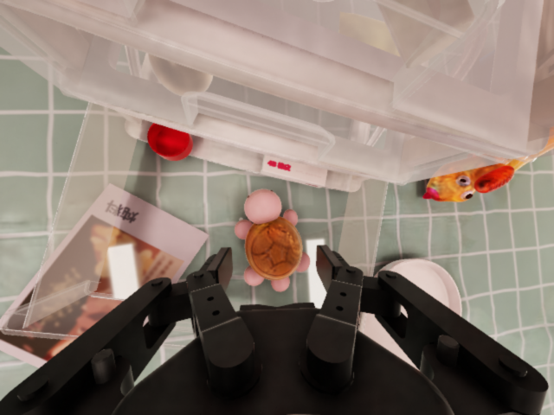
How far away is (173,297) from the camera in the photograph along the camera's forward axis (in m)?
0.095

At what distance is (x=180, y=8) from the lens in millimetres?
54

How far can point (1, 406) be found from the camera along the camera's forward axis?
0.152 feet

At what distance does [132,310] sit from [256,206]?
0.307 ft

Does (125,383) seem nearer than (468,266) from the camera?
Yes

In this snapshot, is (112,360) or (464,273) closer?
(112,360)

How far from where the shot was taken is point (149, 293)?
8.9cm

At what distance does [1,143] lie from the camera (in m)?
0.152

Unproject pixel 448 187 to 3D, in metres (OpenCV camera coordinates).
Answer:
(0.168, -0.020, 0.193)

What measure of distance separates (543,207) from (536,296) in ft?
0.363

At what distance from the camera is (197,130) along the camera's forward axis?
0.113 m

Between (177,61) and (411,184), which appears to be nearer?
(177,61)

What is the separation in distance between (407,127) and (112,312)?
0.130 m

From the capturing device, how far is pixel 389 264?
7.98 inches

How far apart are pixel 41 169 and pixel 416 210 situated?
13.51 inches

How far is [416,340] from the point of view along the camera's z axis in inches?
3.06

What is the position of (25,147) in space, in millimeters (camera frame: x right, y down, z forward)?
(-197, -47, 155)
